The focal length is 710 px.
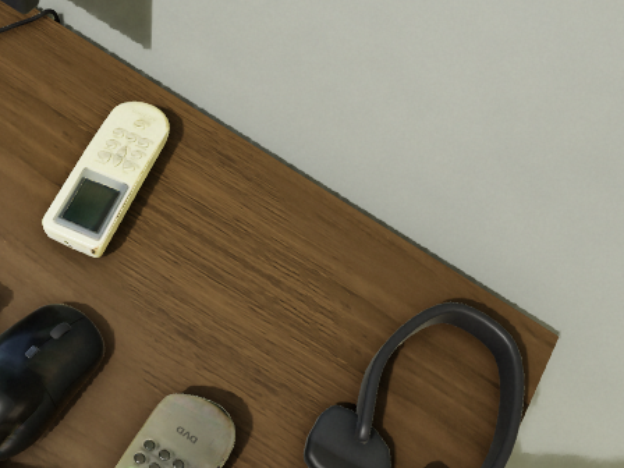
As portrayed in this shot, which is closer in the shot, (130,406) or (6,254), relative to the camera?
(130,406)

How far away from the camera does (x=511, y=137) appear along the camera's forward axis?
0.451m

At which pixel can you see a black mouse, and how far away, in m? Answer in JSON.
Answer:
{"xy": [24, 358], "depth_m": 0.416}

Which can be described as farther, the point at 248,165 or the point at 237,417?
the point at 248,165

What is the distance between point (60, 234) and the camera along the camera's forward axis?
477 millimetres

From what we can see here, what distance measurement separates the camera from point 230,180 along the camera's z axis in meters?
0.551

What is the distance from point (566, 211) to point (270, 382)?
225mm

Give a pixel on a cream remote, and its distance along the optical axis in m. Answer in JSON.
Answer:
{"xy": [131, 142], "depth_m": 0.523}

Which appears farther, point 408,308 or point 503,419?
point 408,308

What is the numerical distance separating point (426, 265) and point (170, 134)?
0.731ft

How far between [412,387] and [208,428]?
15.2 cm

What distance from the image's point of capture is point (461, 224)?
1.755 ft

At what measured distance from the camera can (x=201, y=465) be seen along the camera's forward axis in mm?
420

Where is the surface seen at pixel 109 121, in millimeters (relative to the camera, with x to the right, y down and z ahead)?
(-149, -82, 528)

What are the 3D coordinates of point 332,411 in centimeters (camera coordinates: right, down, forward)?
(1.3, 11.7, 46.4)

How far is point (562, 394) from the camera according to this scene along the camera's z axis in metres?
0.630

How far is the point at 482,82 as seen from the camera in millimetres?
433

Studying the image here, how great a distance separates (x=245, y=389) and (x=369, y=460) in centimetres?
9.4

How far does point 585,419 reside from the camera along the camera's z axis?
63.9 cm
